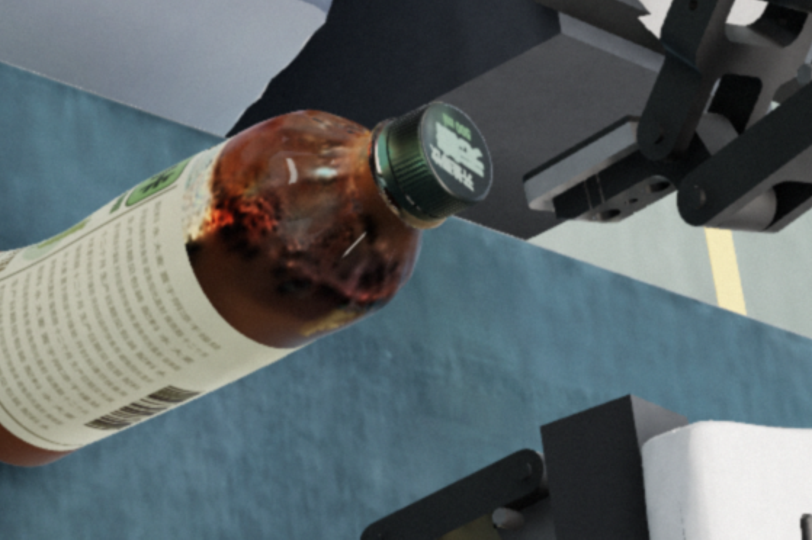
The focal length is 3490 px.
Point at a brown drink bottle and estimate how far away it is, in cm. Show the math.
Position in the image: (58, 315)
Edges: (134, 187), (224, 385)
Size in the image = √((224 − 134)² + (385 − 187)²) = 217 px
Physical size ≈ 6.3 cm
Depth = focal length × physical size ÷ size in the image = 3490 × 6.3 ÷ 217 = 101.3 cm
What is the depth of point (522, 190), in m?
1.52
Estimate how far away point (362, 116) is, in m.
1.46
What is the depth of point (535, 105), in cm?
144.5
